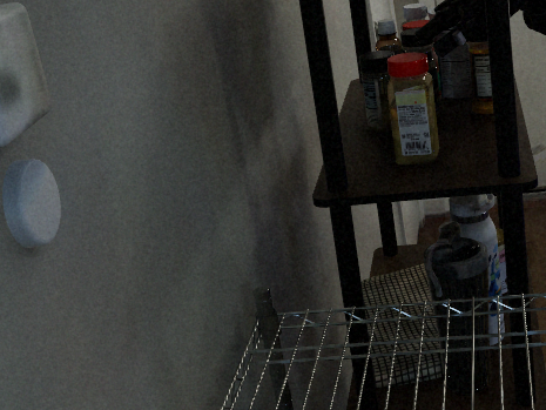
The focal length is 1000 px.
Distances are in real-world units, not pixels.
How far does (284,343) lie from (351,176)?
31.6 centimetres

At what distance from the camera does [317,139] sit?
78.82 inches

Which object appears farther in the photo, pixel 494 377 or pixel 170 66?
pixel 494 377

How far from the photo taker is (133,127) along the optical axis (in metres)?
1.019

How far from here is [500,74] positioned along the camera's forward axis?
4.038 feet

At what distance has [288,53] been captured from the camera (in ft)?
5.942

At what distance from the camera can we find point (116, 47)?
39.35 inches

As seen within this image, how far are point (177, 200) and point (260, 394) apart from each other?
0.372m

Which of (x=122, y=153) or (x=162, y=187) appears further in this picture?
(x=162, y=187)

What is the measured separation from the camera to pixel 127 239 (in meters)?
0.972

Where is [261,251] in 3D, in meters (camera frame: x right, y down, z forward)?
(-0.017, 0.069, 1.466)

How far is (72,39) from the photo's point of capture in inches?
35.35

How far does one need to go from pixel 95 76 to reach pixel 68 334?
25.2 cm

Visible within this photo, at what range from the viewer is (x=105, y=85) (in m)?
0.960

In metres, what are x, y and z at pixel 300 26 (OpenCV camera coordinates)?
(0.053, -0.349, 1.950)

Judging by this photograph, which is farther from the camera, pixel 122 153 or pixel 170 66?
pixel 170 66

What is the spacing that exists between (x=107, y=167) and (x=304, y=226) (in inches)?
34.35

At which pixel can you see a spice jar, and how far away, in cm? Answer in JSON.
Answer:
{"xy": [413, 135], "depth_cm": 136.2}
